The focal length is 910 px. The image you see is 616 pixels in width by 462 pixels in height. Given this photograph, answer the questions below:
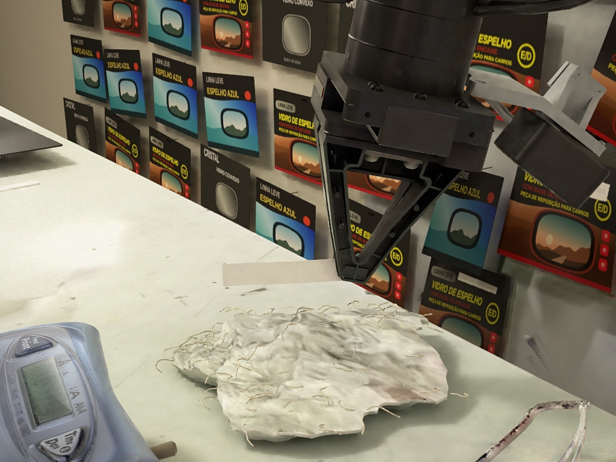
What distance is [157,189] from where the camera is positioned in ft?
2.49

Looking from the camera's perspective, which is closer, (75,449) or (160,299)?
(75,449)

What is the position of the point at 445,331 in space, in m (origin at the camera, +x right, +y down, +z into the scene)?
(0.077, 0.056, 0.506)

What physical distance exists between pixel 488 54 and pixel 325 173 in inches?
46.71

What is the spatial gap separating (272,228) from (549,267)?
818 millimetres

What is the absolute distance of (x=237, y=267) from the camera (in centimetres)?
44.5

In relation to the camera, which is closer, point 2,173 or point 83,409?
point 83,409

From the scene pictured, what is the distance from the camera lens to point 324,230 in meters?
2.07

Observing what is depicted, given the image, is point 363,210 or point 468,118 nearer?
point 468,118

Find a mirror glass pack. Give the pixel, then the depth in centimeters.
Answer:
[462, 219], 161.2 centimeters

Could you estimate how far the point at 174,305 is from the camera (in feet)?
1.76

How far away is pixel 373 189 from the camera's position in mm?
1835

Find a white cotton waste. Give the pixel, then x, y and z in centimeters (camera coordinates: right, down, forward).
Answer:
[334,373], at (1.2, 6.7, 42.3)

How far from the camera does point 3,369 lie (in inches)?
13.76

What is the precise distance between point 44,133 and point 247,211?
131.1 centimetres

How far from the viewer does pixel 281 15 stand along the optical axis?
6.478 ft

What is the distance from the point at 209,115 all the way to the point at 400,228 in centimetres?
188.8

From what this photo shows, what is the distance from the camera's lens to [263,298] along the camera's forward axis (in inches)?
21.60

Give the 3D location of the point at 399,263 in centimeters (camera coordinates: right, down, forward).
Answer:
(18.6, 6.5, 184.4)
